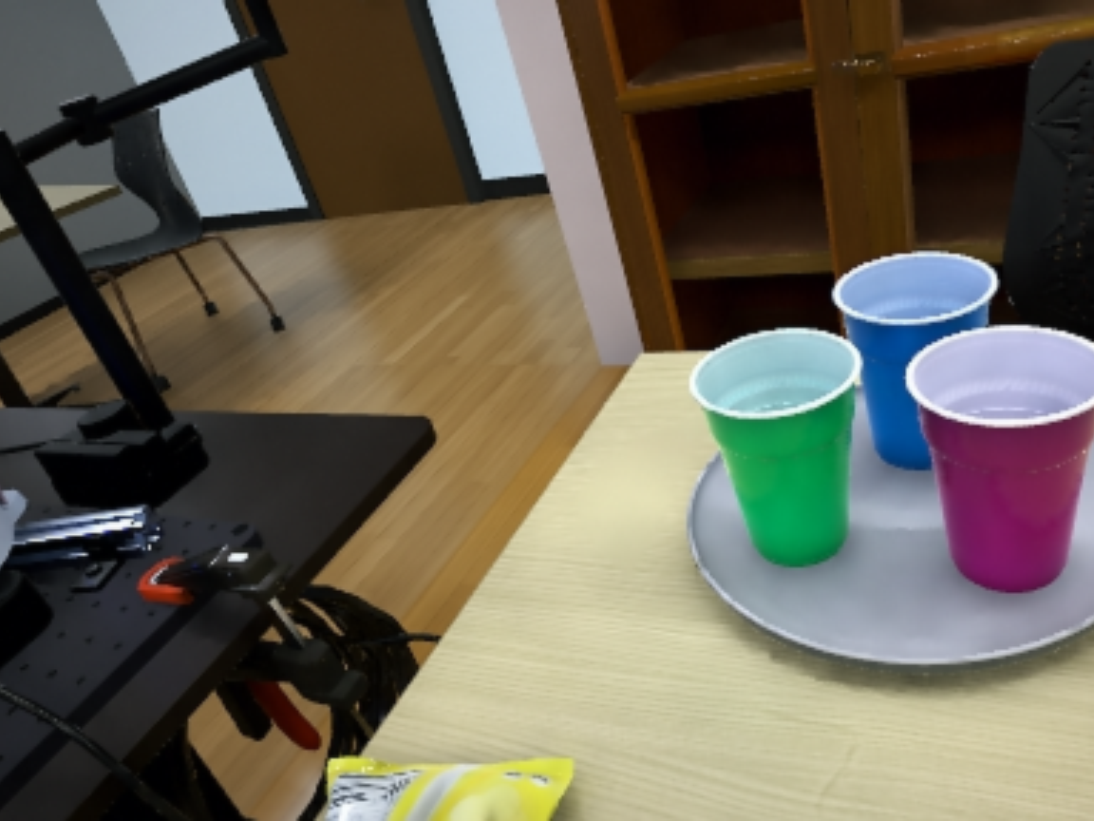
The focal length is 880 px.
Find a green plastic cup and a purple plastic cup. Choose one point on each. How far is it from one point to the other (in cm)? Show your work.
Green plastic cup: pixel (801, 411), depth: about 44.0 cm
Purple plastic cup: pixel (1018, 414), depth: about 47.4 cm
Offset across the image: about 12.4 cm
Depth offset = 47.4 - 44.0 = 3.4 cm
Total distance = sqrt(offset across the image^2 + depth offset^2) = sqrt(12.4^2 + 3.4^2) = 12.9 cm
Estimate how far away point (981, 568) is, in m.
0.459
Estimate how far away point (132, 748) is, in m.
0.446
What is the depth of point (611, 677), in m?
0.484
